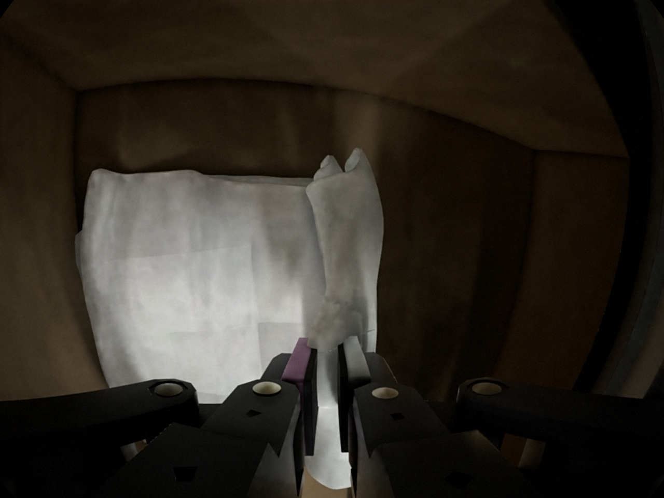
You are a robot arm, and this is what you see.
**What's the depth of the point at 411,244 in this frame?
(a) 79.6 centimetres
(b) 40.4 centimetres
(c) 20.5 centimetres**
(c) 20.5 centimetres

**depth of the point at 405,41
(a) 8.4 centimetres
(b) 5.3 centimetres
(c) 2.1 centimetres
(d) 3.3 centimetres**
(a) 8.4 centimetres

**From this vantage point, how far off is the point at 218,127?
(a) 30.9 centimetres
(b) 12.8 centimetres
(c) 47.8 centimetres
(d) 19.9 centimetres**
(b) 12.8 centimetres

**Along the camera's viewing axis, how much farther is the point at 331,102 than the point at 477,81?
(a) 4.1 centimetres
(b) 6.1 centimetres**
(a) 4.1 centimetres

**Is the point at 354,93 out past 7 centimetres from the camera?
(a) No
(b) Yes**
(b) Yes

**What's the spatial distance between the point at 354,93 and the point at 477,81?
(a) 11.3 centimetres
(b) 7.6 centimetres**
(b) 7.6 centimetres

